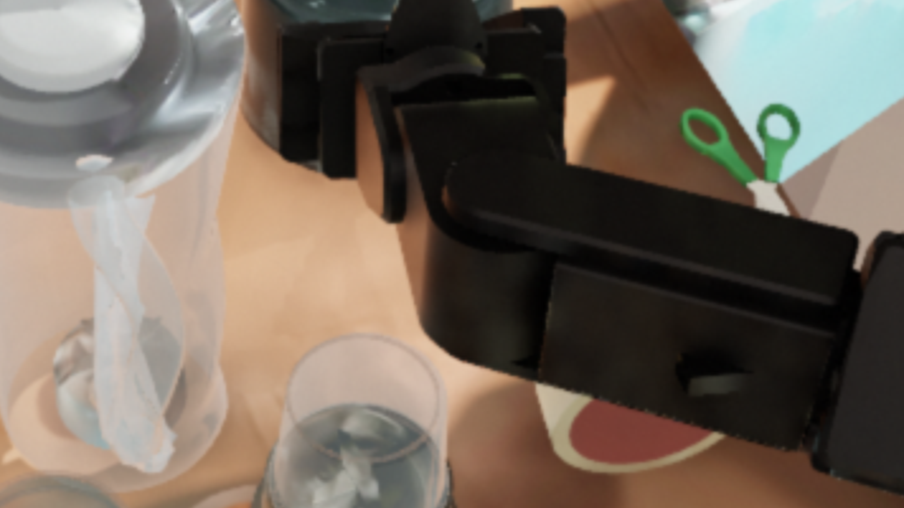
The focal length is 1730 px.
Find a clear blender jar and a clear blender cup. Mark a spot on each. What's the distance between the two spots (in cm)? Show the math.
Clear blender jar: pixel (64, 168), depth ≈ 63.6 cm
Clear blender cup: pixel (361, 394), depth ≈ 74.3 cm
Difference in the image plane ≈ 14.6 cm
Depth difference = 74.3 - 63.6 = 10.7 cm
Straight-line distance = √(difference in the image plane² + depth difference²) = √(14.6² + 10.7²) = 18.1 cm
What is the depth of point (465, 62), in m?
0.73
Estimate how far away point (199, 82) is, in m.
0.67
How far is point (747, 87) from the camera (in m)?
1.49
